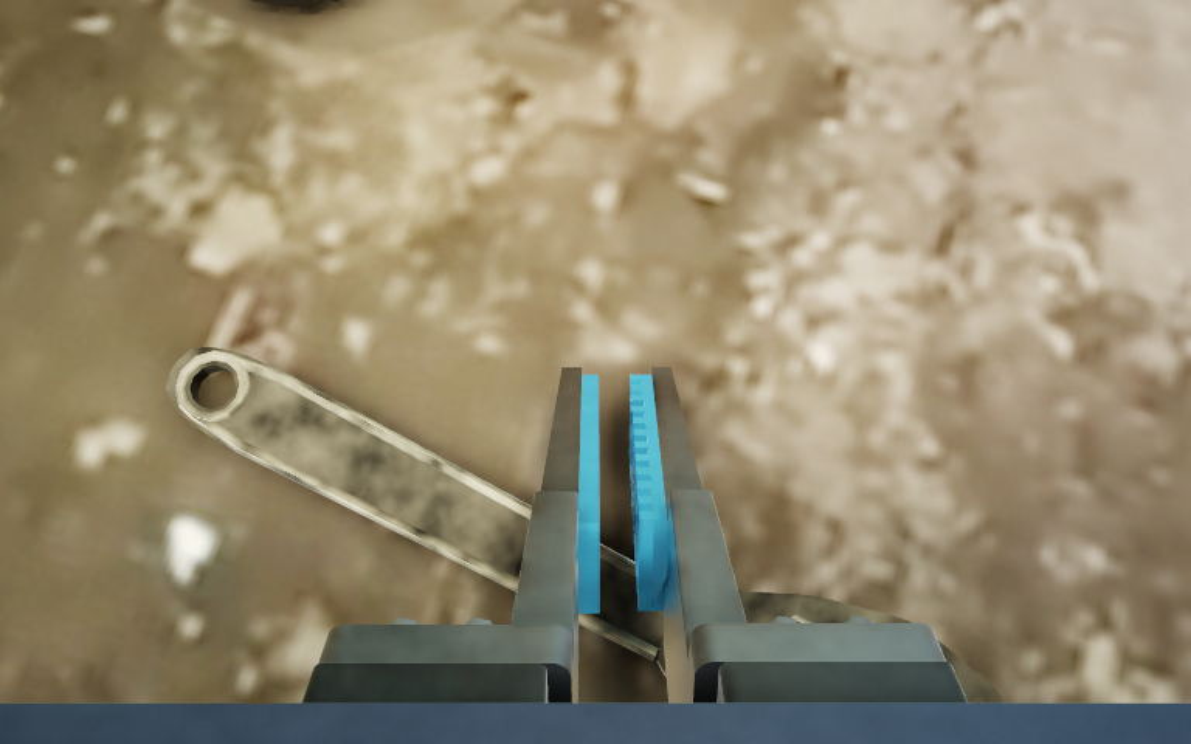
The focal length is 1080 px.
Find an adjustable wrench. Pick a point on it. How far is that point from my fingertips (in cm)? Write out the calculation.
Where the fingertips would meet: pixel (616, 411), depth: about 19.7 cm
Adjustable wrench: pixel (461, 530), depth: about 19.7 cm
Forward = object depth - fingertip depth = 19.7 - 19.7 = 0.0 cm
Right of the fingertips: about -2.8 cm
Down from the fingertips: about 2.2 cm
Straight-line distance = sqrt(forward^2 + right^2 + down^2) = sqrt(0.0^2 + (-2.8)^2 + 2.2^2) = 3.6 cm
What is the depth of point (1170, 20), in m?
0.232
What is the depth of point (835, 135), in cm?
22.5
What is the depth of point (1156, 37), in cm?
23.1
